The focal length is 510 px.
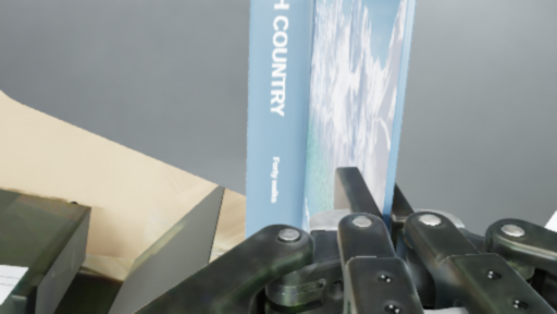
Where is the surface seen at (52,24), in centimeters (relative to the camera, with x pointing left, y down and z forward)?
(24.0, -14.0, 54.2)

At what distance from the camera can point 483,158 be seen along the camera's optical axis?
618 mm

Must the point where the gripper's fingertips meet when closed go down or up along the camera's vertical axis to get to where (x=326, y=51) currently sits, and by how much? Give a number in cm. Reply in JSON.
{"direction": "up", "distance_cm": 6.5}

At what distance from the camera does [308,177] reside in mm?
326

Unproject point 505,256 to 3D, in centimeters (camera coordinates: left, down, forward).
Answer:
(-5.2, 2.3, 11.7)

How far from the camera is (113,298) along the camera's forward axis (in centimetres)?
129.2

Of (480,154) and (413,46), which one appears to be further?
(480,154)

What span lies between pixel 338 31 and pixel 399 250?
0.379ft

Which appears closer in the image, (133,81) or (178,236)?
(133,81)

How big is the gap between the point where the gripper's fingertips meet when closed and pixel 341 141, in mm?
38

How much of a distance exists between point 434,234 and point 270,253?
1.52 inches

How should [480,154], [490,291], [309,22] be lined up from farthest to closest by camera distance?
[480,154]
[309,22]
[490,291]

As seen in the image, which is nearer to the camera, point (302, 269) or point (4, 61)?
point (302, 269)

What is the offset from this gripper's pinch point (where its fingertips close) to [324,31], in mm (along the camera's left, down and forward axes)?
(3, -78, 94)

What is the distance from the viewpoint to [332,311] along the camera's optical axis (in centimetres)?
12.3

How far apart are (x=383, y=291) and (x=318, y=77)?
0.683ft

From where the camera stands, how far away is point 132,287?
125.7cm

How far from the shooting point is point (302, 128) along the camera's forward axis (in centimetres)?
33.9

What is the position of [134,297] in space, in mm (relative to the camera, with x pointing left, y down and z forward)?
(335, 325, 1185)

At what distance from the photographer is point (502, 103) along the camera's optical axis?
1.952ft

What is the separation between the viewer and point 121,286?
133.5 cm

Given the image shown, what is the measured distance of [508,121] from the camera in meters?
0.603

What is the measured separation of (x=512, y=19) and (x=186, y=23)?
35.7cm

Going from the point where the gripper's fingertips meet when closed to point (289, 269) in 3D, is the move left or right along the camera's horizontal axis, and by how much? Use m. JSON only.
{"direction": "left", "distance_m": 0.025}

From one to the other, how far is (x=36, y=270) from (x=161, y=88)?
65.6 centimetres

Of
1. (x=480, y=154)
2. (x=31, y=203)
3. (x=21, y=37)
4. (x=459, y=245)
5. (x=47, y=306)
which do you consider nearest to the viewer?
(x=459, y=245)
